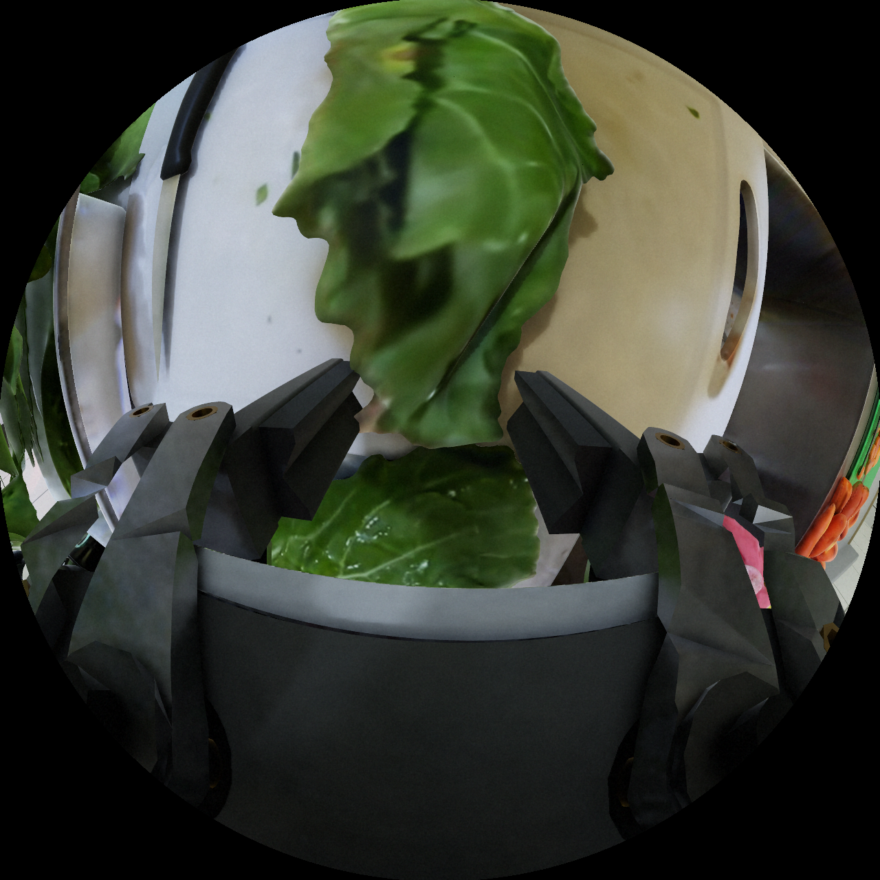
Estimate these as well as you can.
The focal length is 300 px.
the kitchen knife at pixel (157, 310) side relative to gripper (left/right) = left
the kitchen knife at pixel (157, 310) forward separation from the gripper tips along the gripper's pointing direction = 2.8 cm
